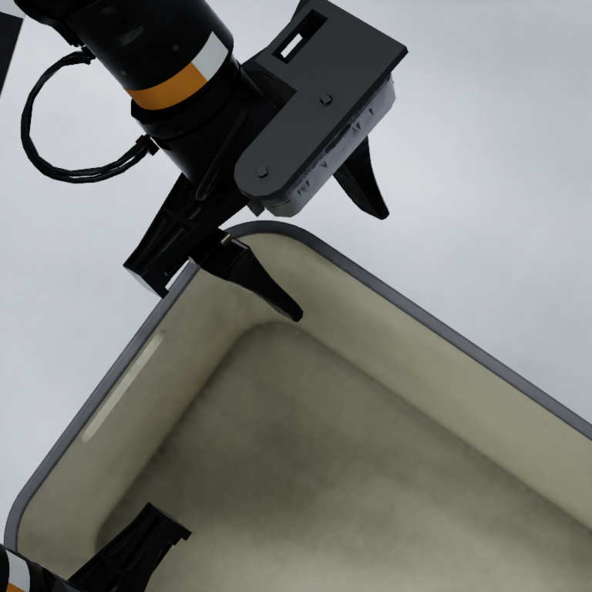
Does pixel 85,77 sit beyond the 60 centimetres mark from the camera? yes
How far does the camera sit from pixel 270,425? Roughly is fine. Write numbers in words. one hundred fourteen centimetres
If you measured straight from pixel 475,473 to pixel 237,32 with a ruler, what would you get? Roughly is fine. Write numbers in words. thirty-four centimetres
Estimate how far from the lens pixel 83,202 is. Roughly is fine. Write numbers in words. one hundred seventeen centimetres
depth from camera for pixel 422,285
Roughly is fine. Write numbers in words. one hundred sixteen centimetres
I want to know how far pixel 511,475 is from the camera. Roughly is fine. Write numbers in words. one hundred thirteen centimetres
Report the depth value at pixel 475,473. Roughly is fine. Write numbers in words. one hundred thirteen centimetres
